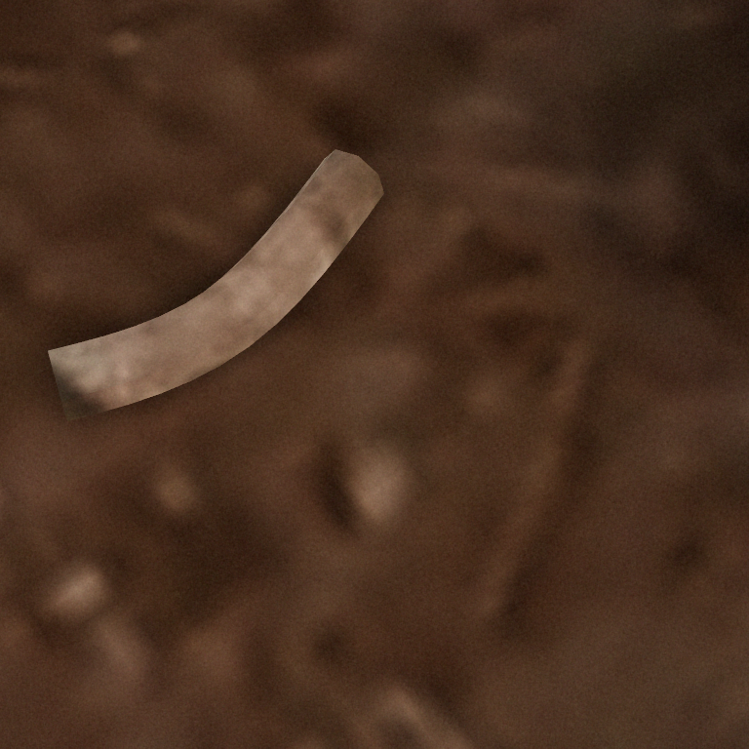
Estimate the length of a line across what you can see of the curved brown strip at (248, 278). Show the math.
Physical size ≈ 7.5 cm
Edge pixels: (63, 408), (382, 185)
Apparent size = sqrt((382 - 63)^2 + (408 - 185)^2) = 389 px
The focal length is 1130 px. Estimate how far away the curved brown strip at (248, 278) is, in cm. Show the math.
Depth = focal length * physical size / apparent size = 1130 * 7.5 / 389 = 21.8 cm
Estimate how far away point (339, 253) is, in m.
0.218
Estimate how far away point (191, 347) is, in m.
0.202
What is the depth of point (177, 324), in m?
0.202
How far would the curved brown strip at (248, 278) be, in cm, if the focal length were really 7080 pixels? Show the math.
Depth = focal length * physical size / apparent size = 7080 * 7.5 / 389 = 136.5 cm
